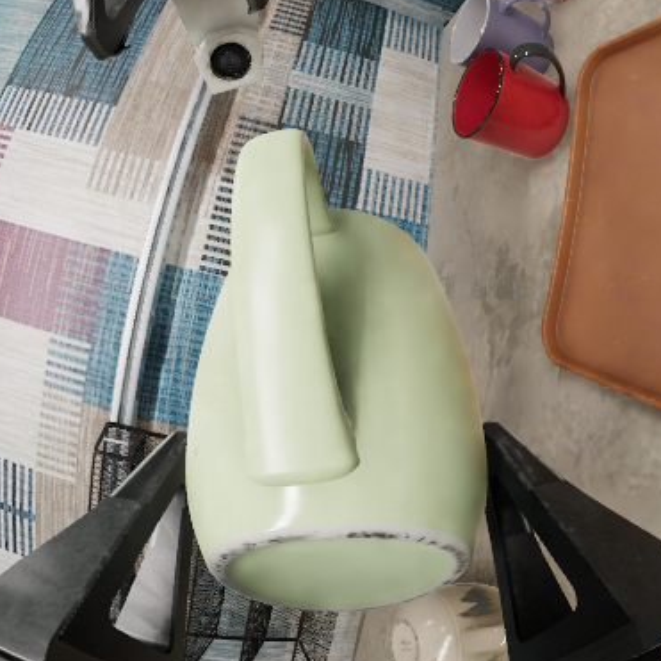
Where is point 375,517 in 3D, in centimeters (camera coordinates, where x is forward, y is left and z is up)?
(6.6, -0.7, -3.1)

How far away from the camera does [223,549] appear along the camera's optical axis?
7.2 centimetres

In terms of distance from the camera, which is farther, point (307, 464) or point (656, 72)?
point (656, 72)

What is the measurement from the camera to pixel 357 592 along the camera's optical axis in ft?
0.299

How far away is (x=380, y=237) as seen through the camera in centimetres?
12.6

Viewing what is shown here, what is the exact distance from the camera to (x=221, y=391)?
88 millimetres

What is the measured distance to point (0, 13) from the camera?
0.433 metres

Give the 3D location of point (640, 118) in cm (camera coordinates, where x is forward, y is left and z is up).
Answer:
(22.3, -22.9, 14.2)

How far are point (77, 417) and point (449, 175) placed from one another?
2.021 feet

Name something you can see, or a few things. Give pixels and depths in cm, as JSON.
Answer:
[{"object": "light green mug", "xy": [373, 501], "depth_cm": 6.7}, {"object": "black wire mesh shelf", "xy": [253, 644], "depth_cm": 46.8}, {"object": "purple mug", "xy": [499, 25], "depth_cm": 29.8}, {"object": "red mug", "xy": [519, 118], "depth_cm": 29.5}]

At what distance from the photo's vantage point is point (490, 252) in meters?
0.427

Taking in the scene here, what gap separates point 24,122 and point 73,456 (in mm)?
493

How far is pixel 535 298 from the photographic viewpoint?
34.7cm

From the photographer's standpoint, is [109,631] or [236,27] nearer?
[109,631]

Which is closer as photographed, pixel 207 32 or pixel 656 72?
pixel 207 32

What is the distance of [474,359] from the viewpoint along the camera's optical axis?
432 mm

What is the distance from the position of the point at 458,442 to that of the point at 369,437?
20 millimetres

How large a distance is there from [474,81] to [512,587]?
410mm
